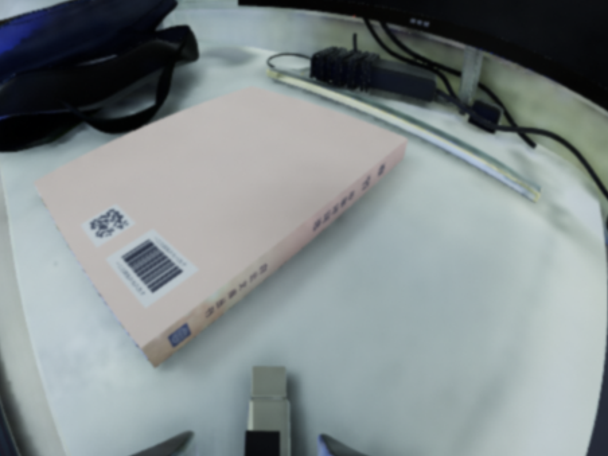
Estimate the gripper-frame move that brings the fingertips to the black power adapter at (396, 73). right 14.0 cm; up 24.7 cm; forward 18.6 cm
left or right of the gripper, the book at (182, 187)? left
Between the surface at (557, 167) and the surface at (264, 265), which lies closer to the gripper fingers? the surface at (264, 265)
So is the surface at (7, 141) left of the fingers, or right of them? left
